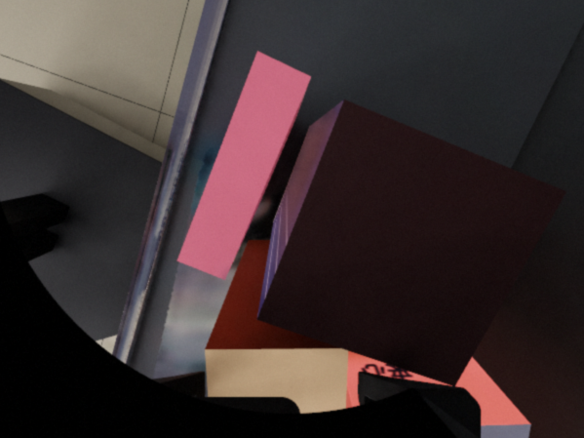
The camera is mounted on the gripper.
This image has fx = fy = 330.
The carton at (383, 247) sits 142 millimeters from the camera.
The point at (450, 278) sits 146 millimeters from the camera.
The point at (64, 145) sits 891 millimeters from the camera.
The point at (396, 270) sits 145 millimeters from the camera.
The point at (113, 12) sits 1039 millimeters from the camera.
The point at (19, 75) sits 1074 millimeters from the camera.
